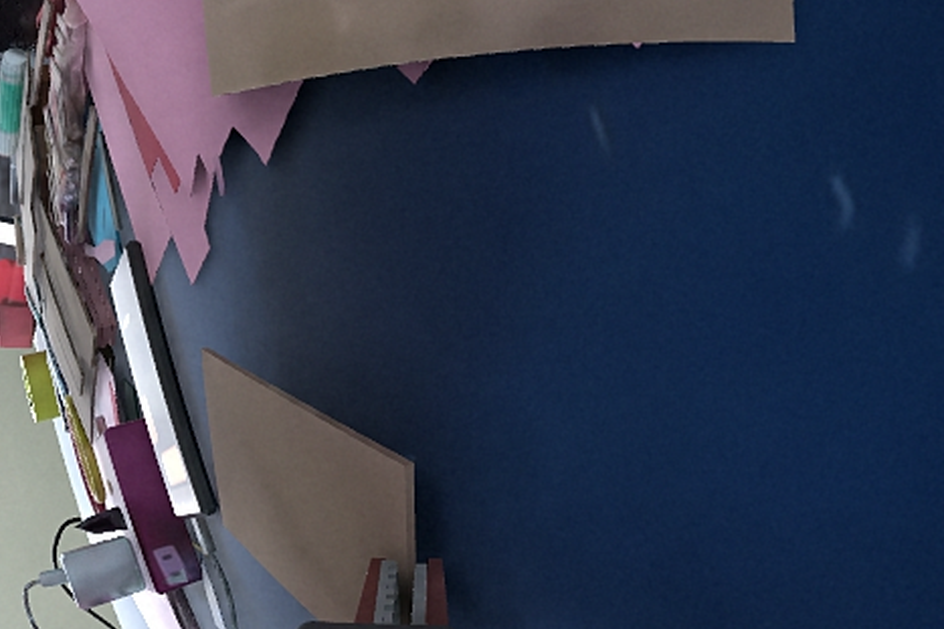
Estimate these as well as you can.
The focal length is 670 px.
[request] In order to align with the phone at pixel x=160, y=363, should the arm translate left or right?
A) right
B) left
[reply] B
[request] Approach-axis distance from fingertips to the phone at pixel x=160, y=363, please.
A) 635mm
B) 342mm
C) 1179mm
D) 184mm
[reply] D
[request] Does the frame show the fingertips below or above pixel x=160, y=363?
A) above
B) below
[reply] B
